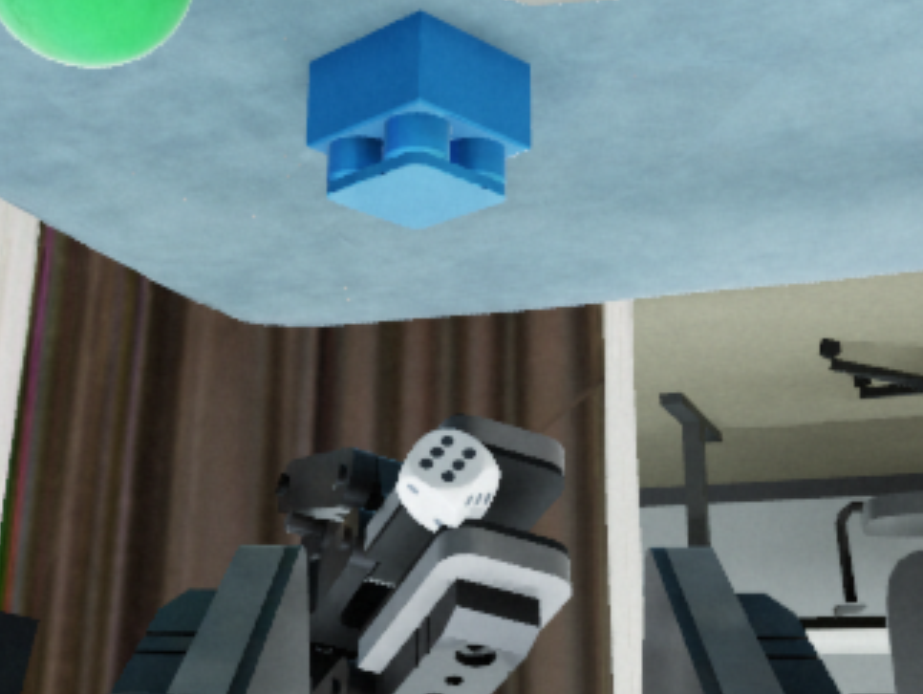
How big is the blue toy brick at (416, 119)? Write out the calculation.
Real size ≈ 8.8 cm
Opposite edges: (306, 119), (529, 119)
Apparent size = 529 − 306 = 223 px
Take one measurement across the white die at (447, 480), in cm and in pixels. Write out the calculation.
Real size ≈ 1.6 cm
Opposite edges: (413, 515), (484, 444)
Apparent size = √((484 − 413)² + (515 − 444)²) = 100 px
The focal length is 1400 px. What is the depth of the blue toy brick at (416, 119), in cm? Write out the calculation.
Distance from the camera = focal length × real size / apparent size = 1400 × 8.8 / 223 = 55.2 cm
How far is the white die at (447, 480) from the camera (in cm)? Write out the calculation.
Distance from the camera = focal length × real size / apparent size = 1400 × 1.6 / 100 = 22.4 cm
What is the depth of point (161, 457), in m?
0.99
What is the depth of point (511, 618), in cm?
21.0
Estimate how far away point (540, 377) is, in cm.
98.0
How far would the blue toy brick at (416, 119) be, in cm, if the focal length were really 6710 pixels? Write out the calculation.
Distance from the camera = focal length × real size / apparent size = 6710 × 8.8 / 223 = 264.8 cm
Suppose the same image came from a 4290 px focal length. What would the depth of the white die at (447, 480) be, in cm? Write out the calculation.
Distance from the camera = focal length × real size / apparent size = 4290 × 1.6 / 100 = 68.6 cm
